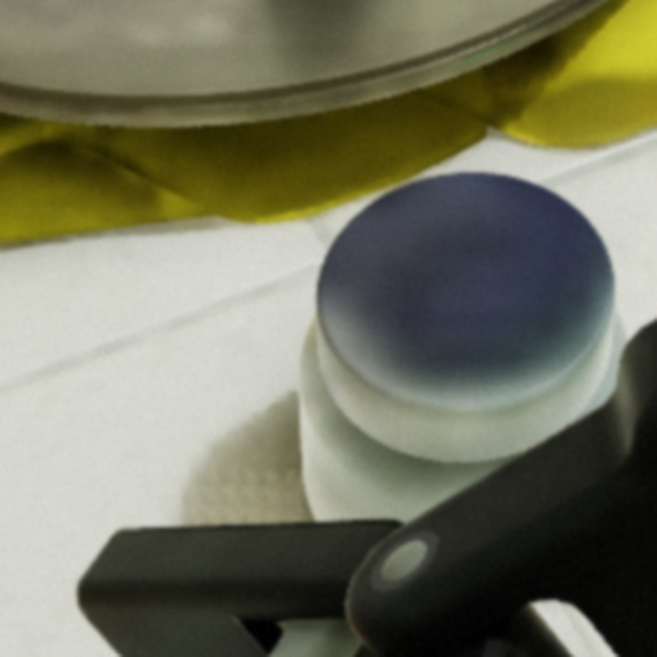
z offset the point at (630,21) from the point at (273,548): 11.6 inches
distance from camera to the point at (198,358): 21.2 inches
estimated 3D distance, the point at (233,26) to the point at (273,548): 10.4 inches
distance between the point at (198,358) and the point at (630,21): 3.5 inches
